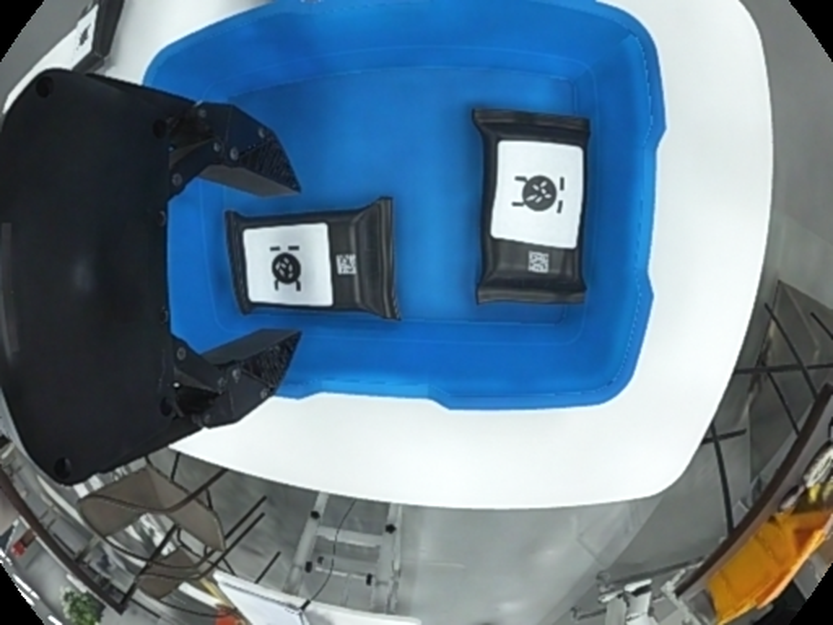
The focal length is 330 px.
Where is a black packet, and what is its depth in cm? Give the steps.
Location: (301, 279)
Edge pixels: (308, 211), (315, 312)
Span in the image = √((315 - 308)² + (312 - 211)²) = 101 px
Physical span ≈ 6.9 cm
Depth = focal length · physical span / span in the image = 330 · 6.9 / 101 = 22.5 cm
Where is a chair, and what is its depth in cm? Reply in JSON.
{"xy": [173, 578], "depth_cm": 90.9}
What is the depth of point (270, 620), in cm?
66.7
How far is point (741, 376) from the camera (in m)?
1.019
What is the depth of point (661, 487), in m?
0.301
